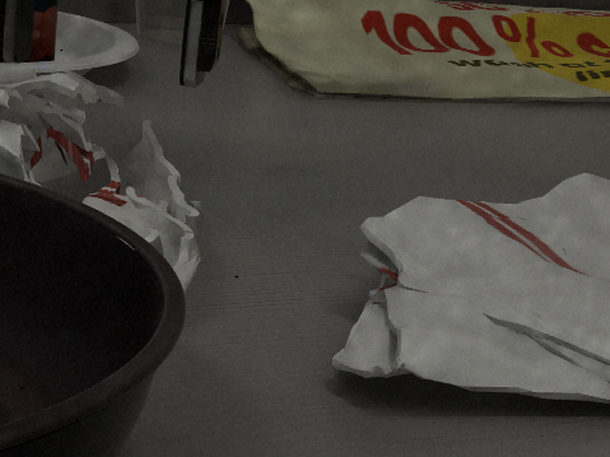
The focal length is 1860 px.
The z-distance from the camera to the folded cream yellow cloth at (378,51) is 119.9 cm.
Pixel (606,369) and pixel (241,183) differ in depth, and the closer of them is pixel (606,369).
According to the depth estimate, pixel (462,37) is 126.1 cm from the camera.
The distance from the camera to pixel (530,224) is 77.2 cm.
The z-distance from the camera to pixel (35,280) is 61.7 cm.
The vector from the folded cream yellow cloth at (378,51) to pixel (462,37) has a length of 8.8 cm.
